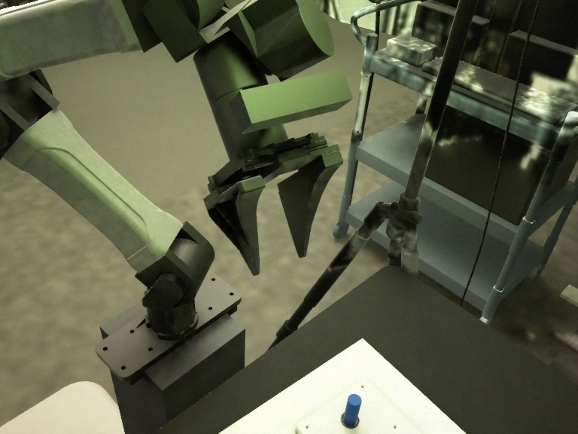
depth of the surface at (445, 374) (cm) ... 70.4
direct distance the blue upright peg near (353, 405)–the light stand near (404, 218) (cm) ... 32.0
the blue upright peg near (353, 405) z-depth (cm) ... 59.5
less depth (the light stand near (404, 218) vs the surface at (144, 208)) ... surface at (144, 208)
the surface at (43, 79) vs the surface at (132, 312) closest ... surface at (43, 79)
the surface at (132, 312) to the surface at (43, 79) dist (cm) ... 33.2
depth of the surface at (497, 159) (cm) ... 146.1
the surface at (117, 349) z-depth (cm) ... 68.3
